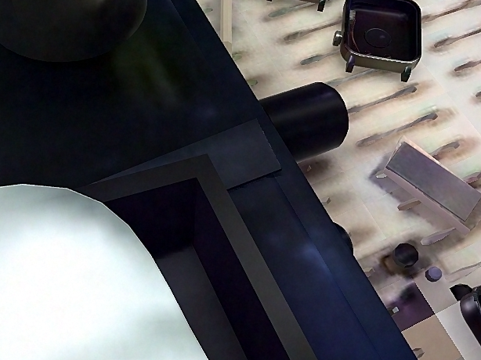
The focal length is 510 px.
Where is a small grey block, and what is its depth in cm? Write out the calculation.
Location: (462, 201)
Edges: (392, 153), (480, 220)
Size in the image = sqrt((480 - 392)^2 + (220 - 153)^2) = 111 px
True size ≈ 4.3 cm
Distance from the camera = focal length * true size / size in the image = 510 * 4.3 / 111 = 19.8 cm
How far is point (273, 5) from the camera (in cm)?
25.7
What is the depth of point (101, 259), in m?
0.063
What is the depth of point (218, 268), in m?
0.113
